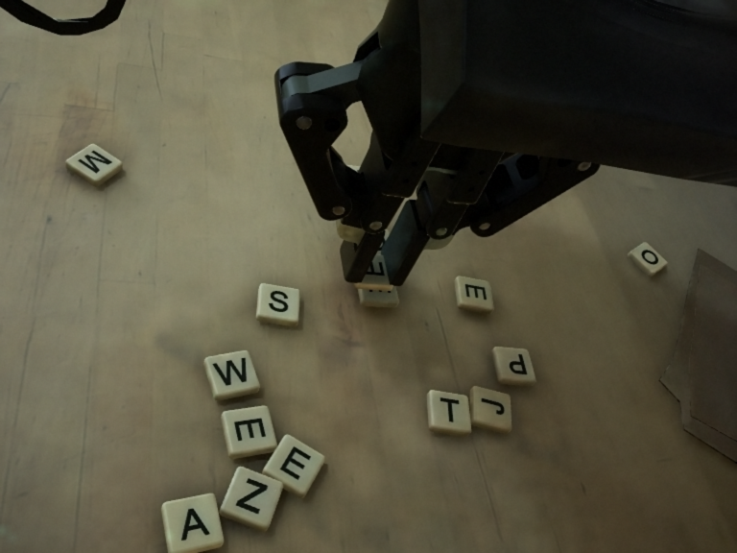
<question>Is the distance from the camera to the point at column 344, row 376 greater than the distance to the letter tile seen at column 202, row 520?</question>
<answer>yes</answer>
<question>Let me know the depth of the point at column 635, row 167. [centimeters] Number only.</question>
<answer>15.7</answer>
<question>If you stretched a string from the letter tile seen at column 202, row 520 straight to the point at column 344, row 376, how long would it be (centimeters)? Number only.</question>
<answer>8.9</answer>
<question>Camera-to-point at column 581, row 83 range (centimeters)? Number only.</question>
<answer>13.4</answer>
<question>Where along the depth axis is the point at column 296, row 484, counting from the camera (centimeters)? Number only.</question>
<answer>26.8</answer>
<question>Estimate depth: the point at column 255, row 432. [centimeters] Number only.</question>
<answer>27.6</answer>
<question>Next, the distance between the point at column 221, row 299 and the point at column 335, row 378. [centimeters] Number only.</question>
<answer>6.3</answer>
